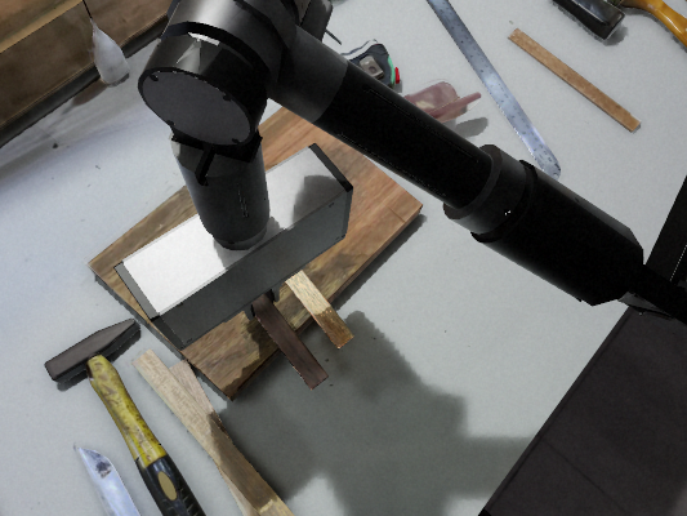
Input: Need depth of the steel ruler near column 477, row 56 from the camera.
Output: 0.728 m
Input: Need depth of the yellow handled hammer near column 156, row 466 from the camera.
Output: 0.507 m
Input: Need depth of the white tapered bottle near column 108, row 58 from the camera.
Output: 0.645 m
Input: Need depth of the spot at pixel column 432, row 306 from the camera.
Output: 0.603 m
Input: Need depth of the spot at pixel column 620, row 115 from the camera.
Output: 0.705 m
Input: Need depth of the spot at pixel column 386, row 114 from the camera.
Output: 0.275 m
Input: Please tell me the depth of the spot at pixel column 420, row 390 as seen from the camera.
Output: 0.570 m
Input: What's the camera's distance to the spot at pixel column 44, row 23?
Output: 0.640 m
